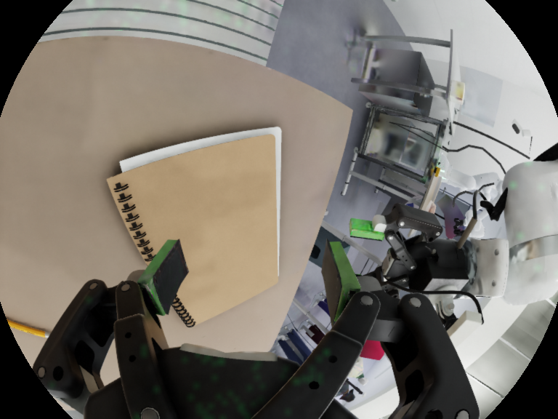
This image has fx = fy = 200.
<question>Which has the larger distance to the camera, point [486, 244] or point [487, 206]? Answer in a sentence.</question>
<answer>It's point [487, 206].</answer>
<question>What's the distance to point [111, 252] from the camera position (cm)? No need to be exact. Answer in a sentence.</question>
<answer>Its depth is about 13cm.</answer>
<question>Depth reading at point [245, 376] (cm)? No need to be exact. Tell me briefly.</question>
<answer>Looks like 4cm.</answer>
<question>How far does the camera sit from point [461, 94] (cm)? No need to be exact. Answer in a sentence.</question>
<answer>It's 77cm away.</answer>
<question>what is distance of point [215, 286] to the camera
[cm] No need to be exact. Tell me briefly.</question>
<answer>21cm or so.</answer>
